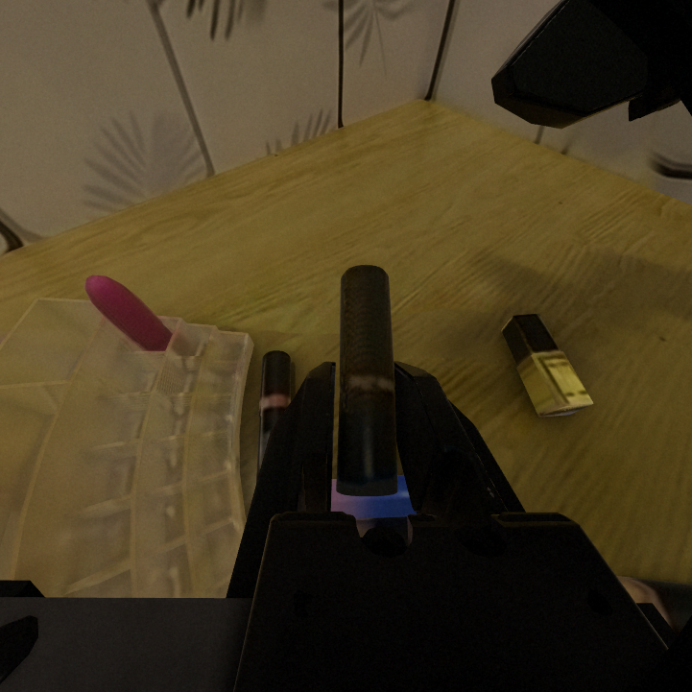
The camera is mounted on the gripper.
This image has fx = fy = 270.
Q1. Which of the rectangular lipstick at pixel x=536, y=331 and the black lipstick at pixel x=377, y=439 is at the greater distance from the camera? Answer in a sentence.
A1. Between the rectangular lipstick at pixel x=536, y=331 and the black lipstick at pixel x=377, y=439, the more distant from the lens is the rectangular lipstick.

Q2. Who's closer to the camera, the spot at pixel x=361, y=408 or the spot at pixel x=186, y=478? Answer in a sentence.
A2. Of the two, the spot at pixel x=361, y=408 and the spot at pixel x=186, y=478, the one nearest the camera is the spot at pixel x=361, y=408.

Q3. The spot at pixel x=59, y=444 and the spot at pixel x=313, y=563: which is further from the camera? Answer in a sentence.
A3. For the spot at pixel x=59, y=444 versus the spot at pixel x=313, y=563, the deeper object is the spot at pixel x=59, y=444.

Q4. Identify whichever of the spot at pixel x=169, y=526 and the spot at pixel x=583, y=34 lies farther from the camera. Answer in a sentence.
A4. Checking the spot at pixel x=169, y=526 against the spot at pixel x=583, y=34, the farther from the camera turns out to be the spot at pixel x=169, y=526.

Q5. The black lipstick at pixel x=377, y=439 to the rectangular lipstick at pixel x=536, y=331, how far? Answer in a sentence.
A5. The straight-line distance between the black lipstick at pixel x=377, y=439 and the rectangular lipstick at pixel x=536, y=331 is 0.162 meters.

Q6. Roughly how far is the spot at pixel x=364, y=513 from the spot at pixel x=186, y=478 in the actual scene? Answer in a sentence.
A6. The estimated distance from the spot at pixel x=186, y=478 to the spot at pixel x=364, y=513 is 0.090 meters.

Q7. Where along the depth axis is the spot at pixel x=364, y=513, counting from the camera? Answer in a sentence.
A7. The spot at pixel x=364, y=513 is at a depth of 0.133 meters.

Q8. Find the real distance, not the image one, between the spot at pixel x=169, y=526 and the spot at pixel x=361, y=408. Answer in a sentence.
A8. The real-world distance between the spot at pixel x=169, y=526 and the spot at pixel x=361, y=408 is approximately 0.130 meters.

